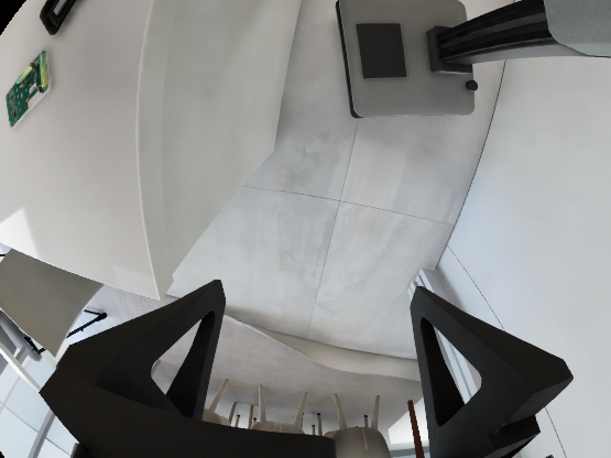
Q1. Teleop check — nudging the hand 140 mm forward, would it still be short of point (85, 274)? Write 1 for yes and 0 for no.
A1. 0

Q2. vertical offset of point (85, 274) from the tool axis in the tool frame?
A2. Down: 90 mm

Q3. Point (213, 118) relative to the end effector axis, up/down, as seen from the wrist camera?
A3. Up: 67 mm

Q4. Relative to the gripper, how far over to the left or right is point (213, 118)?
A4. Left: 168 mm

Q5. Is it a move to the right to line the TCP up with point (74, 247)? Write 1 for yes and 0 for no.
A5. 0

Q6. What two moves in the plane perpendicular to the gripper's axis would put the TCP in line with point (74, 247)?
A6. Left: 322 mm and down: 45 mm

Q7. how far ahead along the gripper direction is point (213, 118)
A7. Roughly 309 mm

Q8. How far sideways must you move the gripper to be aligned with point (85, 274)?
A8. Left: 326 mm

